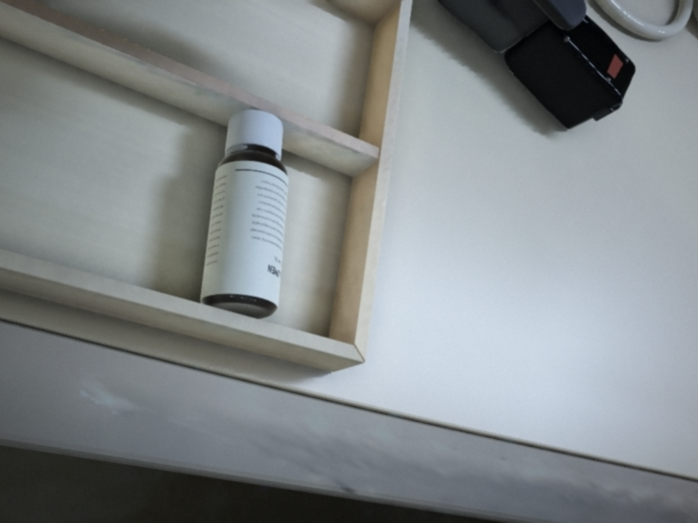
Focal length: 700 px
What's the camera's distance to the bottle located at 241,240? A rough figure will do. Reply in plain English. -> Roughly 10in from the viewpoint.
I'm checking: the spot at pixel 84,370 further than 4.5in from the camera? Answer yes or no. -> yes
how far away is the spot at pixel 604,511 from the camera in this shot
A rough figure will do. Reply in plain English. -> 13in from the camera.
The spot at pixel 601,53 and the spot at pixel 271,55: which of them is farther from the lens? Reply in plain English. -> The more distant is the spot at pixel 601,53.
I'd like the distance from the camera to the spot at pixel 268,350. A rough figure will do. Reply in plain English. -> Somewhere near 10in.
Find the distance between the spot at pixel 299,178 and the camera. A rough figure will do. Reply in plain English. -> Around 12in.
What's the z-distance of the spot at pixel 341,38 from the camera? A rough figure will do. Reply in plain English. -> Depth: 13in.
